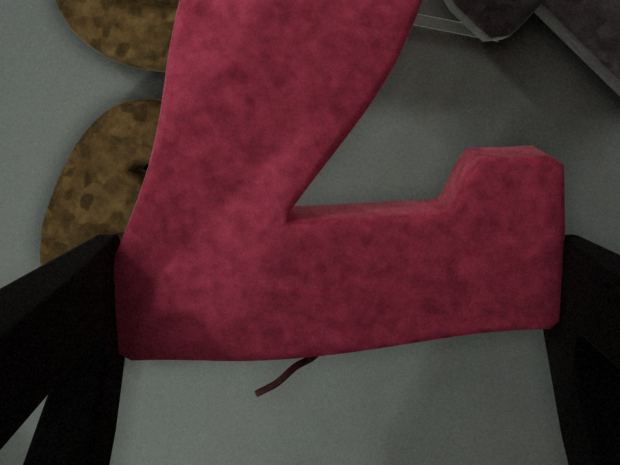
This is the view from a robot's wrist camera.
The pink number at (258, 283) or the spot at (30, 134): which one is farther away from the camera?
A. the spot at (30, 134)
B. the pink number at (258, 283)
Answer:
A. the spot at (30, 134)
Which of the spot at (358, 309) and the spot at (156, 8) is at the front, depth-wise?
A. the spot at (156, 8)
B. the spot at (358, 309)
Answer:
B. the spot at (358, 309)
How far is the spot at (274, 375) from me, looking through this camera?
A. 370mm
B. 170mm
C. 251mm
D. 548mm
Answer:
B. 170mm
For this image, is the spot at (220, 289) less than 60mm away from the camera?
A. Yes
B. No
Answer:
B. No
Camera distance of the spot at (546, 370)?
A. 328mm
B. 161mm
C. 668mm
Answer:
B. 161mm
Can you estimate how far the pink number at (258, 283) is from the spot at (220, 289) in millimeters?
Answer:
5mm
